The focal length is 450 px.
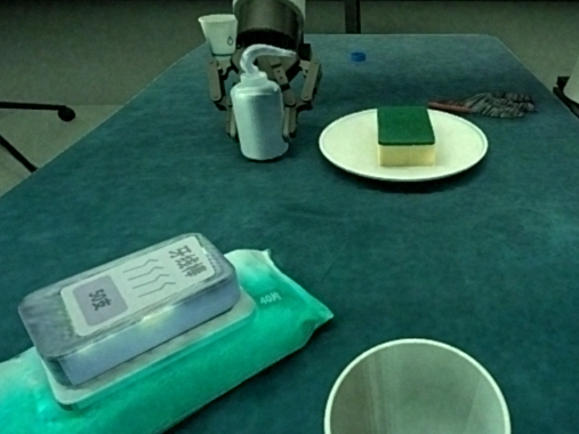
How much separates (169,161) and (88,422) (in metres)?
0.355

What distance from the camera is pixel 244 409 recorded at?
28.1 cm

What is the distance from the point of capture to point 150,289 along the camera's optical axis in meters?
0.275

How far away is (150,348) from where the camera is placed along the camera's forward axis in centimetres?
27.0

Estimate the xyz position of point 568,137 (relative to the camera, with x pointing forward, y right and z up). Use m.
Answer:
(0.513, 0.366, 0.104)

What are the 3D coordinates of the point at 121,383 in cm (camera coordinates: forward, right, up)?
(25.8, -7.9, -8.4)

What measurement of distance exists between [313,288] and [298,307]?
4.8cm

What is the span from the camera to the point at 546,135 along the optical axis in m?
0.525

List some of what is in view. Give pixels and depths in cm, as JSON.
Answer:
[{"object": "white plate", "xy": [466, 141], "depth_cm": 51.4}, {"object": "white bottle", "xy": [250, 112], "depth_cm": 50.6}, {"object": "plastic box", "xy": [94, 367], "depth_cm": 25.6}]

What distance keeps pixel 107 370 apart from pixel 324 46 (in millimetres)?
873

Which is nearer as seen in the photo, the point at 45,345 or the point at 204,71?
the point at 45,345

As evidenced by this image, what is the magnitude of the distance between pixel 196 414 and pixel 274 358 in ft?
0.168

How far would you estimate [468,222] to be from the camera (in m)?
0.396

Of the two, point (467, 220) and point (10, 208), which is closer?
point (467, 220)

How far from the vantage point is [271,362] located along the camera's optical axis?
29.7 cm

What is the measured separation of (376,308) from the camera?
32.7 cm

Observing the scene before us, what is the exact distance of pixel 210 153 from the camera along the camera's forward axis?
577 millimetres

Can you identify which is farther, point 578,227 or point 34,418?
point 578,227
